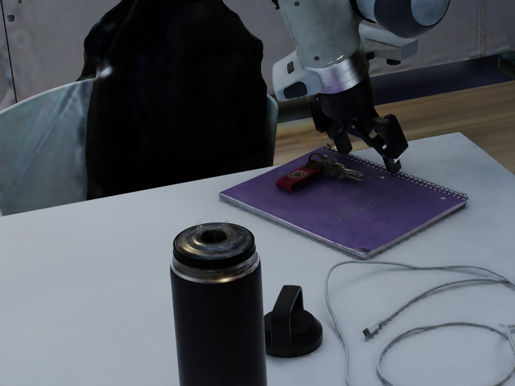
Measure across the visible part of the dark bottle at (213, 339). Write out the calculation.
Physical size ≈ 8.5 cm
Edges: (175, 342), (264, 337)
Apparent size = sqrt((264 - 175)^2 + (342 - 337)^2) = 89 px
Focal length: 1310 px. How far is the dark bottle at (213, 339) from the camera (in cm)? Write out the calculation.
Distance = focal length * physical size / apparent size = 1310 * 8.5 / 89 = 125.1 cm
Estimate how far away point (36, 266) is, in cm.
165.0
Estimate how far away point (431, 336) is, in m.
1.453
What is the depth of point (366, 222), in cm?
168.9
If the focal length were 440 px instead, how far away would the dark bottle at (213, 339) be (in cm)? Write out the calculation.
Distance = focal length * physical size / apparent size = 440 * 8.5 / 89 = 42.0 cm
